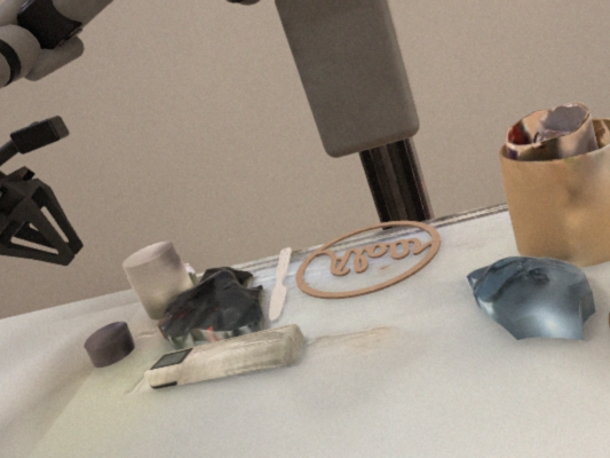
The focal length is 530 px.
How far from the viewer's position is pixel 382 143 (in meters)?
0.89

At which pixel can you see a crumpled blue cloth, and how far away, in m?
(567,298), 0.405 m

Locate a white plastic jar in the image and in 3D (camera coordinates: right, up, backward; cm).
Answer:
(167, 289), at (-17.4, -7.6, -67.7)

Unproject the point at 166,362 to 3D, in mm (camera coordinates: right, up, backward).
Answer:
(-142, -137, -549)

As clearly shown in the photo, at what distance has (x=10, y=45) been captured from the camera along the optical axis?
73.1 cm

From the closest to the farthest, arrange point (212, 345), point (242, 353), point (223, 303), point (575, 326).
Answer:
point (575, 326), point (242, 353), point (212, 345), point (223, 303)

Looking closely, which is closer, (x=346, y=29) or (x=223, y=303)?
(x=223, y=303)

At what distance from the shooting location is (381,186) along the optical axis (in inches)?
41.28

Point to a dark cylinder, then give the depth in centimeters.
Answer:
[104, 354], 62.3 centimeters

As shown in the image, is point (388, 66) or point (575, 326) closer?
point (575, 326)

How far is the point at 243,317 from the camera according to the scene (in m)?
0.58

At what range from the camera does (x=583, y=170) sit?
44.2 cm

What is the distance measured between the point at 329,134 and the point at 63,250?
47.5 cm

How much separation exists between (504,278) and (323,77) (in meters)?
0.52

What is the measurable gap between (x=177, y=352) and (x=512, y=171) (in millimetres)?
385

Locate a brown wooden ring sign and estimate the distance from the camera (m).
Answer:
(416, 250), 0.619 m

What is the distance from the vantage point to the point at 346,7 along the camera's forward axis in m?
0.81

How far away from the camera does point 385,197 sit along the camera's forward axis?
1.06m

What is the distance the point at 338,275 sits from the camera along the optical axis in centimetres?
63.3

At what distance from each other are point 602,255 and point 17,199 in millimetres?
561

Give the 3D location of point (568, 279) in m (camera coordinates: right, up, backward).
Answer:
(0.215, -0.042, -0.424)
